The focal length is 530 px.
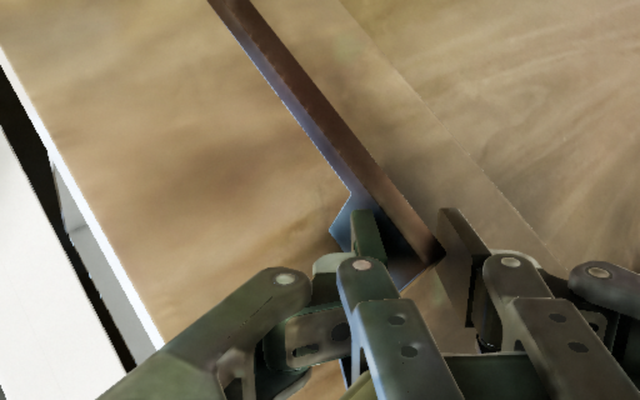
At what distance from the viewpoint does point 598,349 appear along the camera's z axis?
8.9 centimetres

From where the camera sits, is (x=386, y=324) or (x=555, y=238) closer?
(x=386, y=324)

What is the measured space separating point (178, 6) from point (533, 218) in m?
0.23

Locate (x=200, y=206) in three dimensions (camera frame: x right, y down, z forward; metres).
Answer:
(-0.041, 0.002, 0.183)

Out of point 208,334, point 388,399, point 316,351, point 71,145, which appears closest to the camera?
point 388,399

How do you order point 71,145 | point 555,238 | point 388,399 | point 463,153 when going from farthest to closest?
1. point 555,238
2. point 463,153
3. point 71,145
4. point 388,399

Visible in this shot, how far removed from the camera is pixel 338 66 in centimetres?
23.9

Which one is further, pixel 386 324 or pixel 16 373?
pixel 16 373

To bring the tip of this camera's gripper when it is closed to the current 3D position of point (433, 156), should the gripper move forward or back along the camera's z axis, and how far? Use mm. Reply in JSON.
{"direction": "forward", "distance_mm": 55}

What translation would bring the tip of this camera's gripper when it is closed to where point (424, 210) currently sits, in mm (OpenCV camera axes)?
(15, -8, 38)

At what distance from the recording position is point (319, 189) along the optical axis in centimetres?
20.2

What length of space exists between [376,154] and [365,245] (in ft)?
0.27

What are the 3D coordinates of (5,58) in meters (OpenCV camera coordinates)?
(-0.114, -0.051, 0.193)

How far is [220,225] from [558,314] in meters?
0.11

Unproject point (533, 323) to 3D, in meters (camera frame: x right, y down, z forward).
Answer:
(0.039, 0.022, 0.097)

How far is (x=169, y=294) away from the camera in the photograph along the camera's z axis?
6.48 inches

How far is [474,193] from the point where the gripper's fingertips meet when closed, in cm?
6.5

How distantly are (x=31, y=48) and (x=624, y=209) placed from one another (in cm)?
35.4

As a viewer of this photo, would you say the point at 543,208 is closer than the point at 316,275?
No

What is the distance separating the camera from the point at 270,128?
21.0cm

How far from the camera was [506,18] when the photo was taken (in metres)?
0.43

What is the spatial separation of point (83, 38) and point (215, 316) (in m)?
0.15

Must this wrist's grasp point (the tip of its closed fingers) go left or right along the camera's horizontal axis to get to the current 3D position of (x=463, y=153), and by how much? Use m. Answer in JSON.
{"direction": "right", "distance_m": 0.036}

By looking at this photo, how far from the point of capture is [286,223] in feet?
0.62

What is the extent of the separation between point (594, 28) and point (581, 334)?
1.499 feet

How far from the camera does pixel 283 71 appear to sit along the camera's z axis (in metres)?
0.18

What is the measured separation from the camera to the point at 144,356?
0.54m
